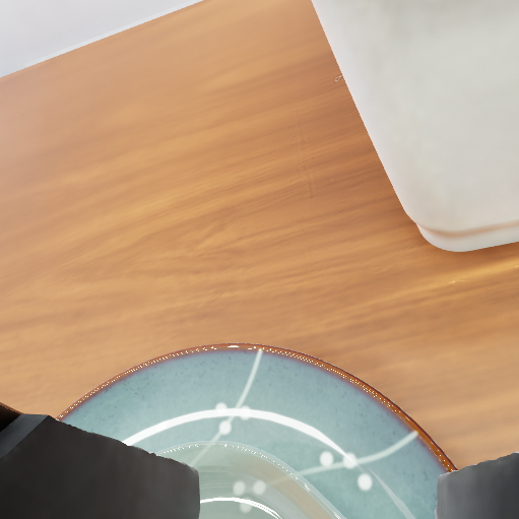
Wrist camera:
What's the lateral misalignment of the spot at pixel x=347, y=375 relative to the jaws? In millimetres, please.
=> right: 10 mm
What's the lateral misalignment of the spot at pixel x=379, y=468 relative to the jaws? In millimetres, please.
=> right: 20 mm
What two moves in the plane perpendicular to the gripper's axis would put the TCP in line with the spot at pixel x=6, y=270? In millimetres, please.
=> left: 234 mm, down: 27 mm
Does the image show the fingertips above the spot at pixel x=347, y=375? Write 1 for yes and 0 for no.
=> 0
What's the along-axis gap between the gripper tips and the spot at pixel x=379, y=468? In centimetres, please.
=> 5.5 cm
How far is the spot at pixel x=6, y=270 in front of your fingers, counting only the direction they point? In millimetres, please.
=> 267 mm
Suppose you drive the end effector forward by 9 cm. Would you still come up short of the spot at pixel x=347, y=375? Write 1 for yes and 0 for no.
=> 0
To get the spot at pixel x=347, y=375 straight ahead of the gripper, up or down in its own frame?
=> down
